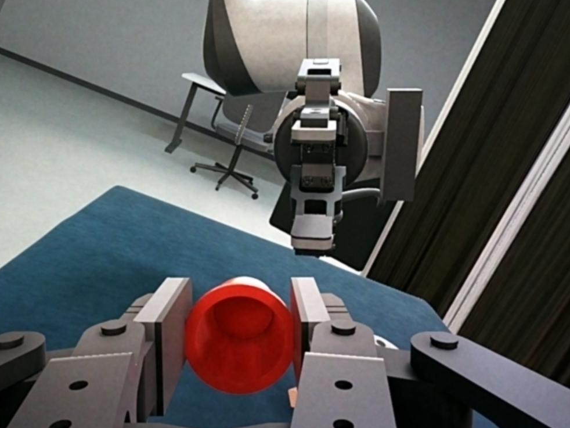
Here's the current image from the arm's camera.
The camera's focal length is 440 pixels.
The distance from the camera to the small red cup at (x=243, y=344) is 0.15 meters.
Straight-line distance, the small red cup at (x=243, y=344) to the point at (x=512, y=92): 1.13 meters.
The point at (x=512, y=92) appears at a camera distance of 1.07 meters.
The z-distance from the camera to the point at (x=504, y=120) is 1.06 meters.
